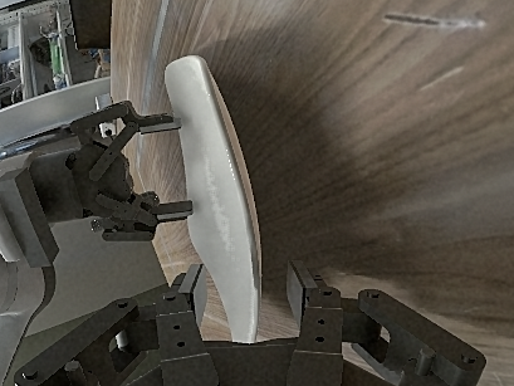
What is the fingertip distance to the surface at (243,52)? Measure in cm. 13.8
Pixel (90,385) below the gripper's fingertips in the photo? yes
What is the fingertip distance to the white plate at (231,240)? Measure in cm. 8.5
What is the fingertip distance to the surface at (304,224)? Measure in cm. 5.1
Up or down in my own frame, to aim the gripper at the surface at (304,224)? up
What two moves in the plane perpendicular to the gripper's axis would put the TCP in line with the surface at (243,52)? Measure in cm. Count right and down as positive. -0.2, -13.1
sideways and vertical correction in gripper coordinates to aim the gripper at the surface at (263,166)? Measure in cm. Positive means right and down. 1.1, -5.7
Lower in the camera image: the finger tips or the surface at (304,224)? the finger tips
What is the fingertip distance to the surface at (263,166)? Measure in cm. 8.0
